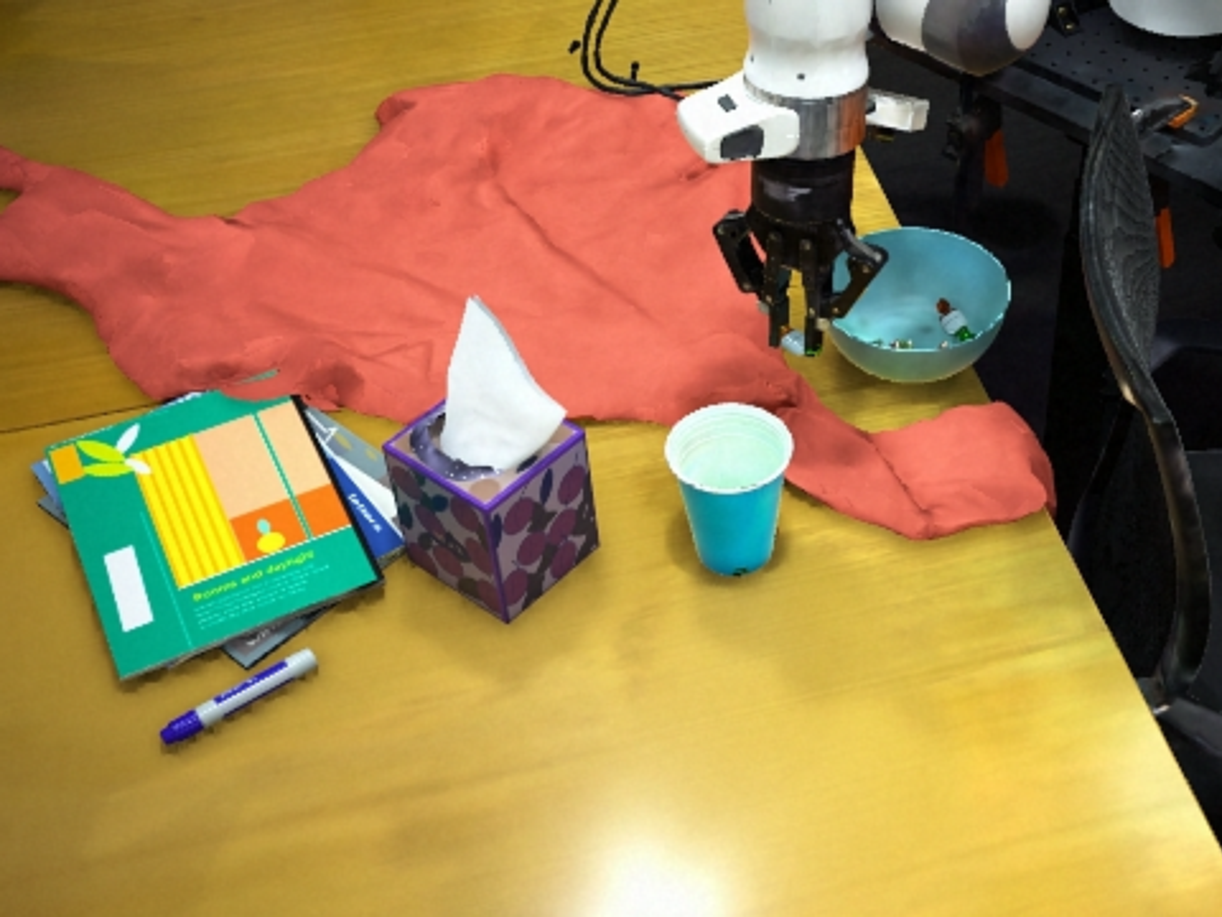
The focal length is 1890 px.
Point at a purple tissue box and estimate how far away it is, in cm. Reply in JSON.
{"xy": [507, 548], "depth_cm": 142.5}
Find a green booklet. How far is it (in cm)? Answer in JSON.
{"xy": [174, 571], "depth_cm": 149.0}
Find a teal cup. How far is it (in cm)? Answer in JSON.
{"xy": [711, 452], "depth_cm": 149.7}
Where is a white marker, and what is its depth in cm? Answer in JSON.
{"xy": [232, 696], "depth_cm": 140.2}
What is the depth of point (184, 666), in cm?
144.5
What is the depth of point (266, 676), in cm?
141.5
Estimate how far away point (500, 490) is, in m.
1.395
